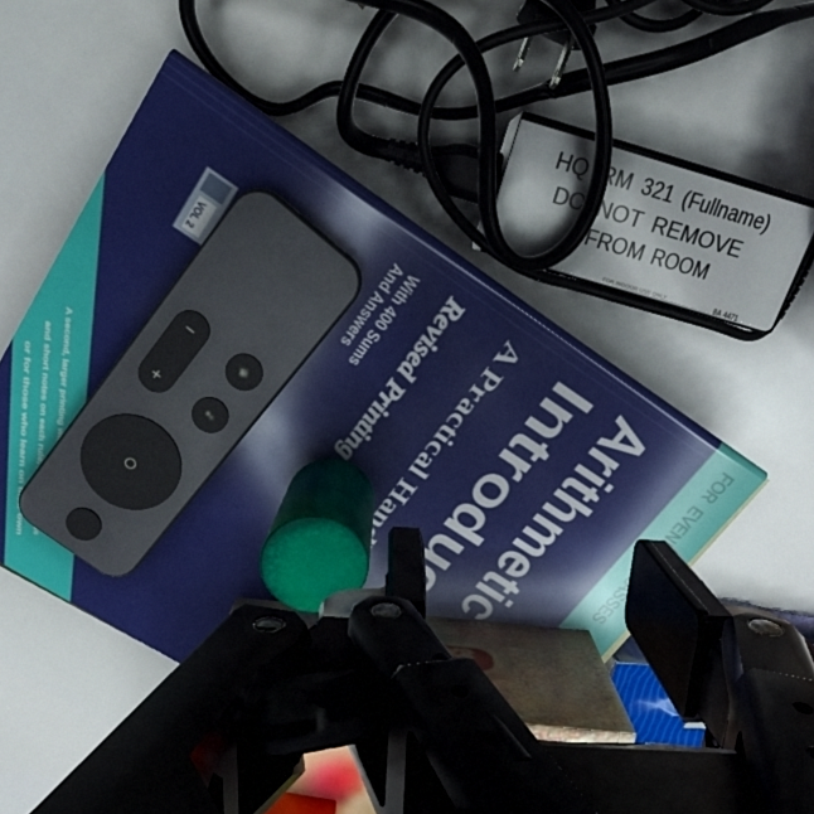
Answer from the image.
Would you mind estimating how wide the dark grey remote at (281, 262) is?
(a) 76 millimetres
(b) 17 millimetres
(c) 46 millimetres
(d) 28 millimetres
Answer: c
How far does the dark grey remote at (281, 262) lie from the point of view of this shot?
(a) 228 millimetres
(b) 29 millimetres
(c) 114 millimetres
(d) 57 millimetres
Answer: a
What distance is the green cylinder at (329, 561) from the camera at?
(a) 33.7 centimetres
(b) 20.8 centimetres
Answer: b
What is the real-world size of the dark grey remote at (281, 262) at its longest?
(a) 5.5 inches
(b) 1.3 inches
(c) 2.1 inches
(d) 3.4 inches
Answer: a
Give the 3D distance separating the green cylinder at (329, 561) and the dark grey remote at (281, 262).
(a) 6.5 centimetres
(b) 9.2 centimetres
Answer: b
